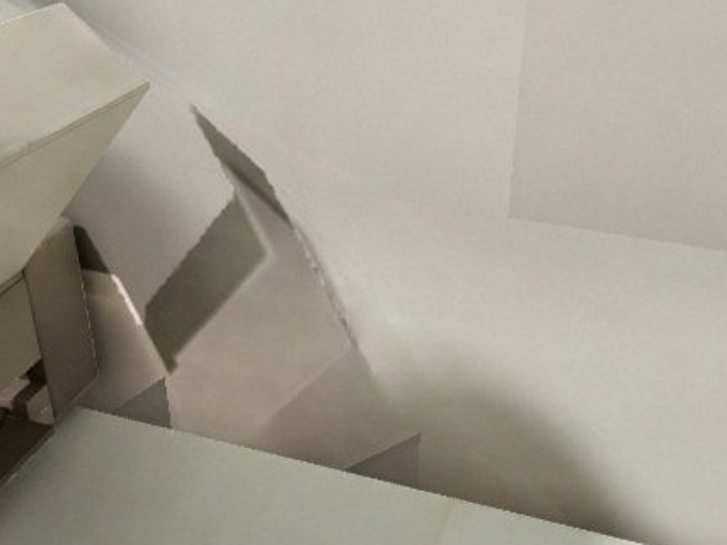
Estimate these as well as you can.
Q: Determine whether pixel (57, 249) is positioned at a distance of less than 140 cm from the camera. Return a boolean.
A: true
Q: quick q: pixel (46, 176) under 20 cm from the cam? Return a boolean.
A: false
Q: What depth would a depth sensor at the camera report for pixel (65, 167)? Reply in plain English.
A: Roughly 44.6 cm from the viewpoint.
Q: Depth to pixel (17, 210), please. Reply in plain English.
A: 43.5 cm.
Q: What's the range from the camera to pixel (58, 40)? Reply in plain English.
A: 43.3 cm, roughly.
